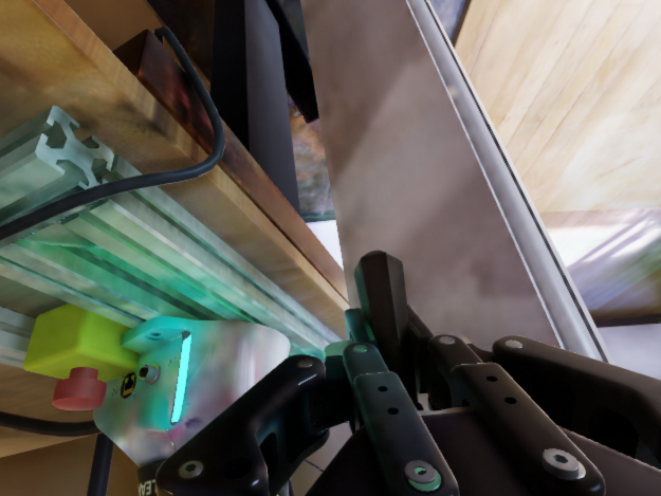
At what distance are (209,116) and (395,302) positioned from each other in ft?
0.556

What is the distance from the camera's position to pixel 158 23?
2.510 ft

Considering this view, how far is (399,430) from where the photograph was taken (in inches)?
3.13

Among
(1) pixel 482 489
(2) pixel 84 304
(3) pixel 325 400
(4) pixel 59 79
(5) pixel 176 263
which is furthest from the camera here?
(2) pixel 84 304

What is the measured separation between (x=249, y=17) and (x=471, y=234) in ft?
1.925

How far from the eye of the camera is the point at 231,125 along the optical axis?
473 millimetres

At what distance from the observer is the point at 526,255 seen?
0.180 m

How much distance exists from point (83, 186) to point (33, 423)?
39.2 cm

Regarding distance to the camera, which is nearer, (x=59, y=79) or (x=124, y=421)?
(x=59, y=79)

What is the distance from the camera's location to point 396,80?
288mm

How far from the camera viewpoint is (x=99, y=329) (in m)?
0.315

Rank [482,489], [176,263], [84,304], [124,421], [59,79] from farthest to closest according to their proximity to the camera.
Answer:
[124,421], [84,304], [176,263], [59,79], [482,489]

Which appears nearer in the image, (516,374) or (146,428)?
(516,374)

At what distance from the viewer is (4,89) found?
185 millimetres

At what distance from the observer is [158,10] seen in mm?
833

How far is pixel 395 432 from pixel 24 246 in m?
0.250

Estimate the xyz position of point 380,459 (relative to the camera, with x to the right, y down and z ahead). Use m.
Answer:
(0.010, 0.042, 0.075)

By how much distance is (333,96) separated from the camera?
34.7 centimetres

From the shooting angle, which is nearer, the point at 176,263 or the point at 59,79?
the point at 59,79

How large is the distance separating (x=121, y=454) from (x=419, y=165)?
126.1 centimetres

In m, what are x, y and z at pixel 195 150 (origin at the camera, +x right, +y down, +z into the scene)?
(-0.085, -0.061, 0.243)

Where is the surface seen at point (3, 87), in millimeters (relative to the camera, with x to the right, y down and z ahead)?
(-159, -78, 184)

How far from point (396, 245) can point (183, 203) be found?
0.482 feet
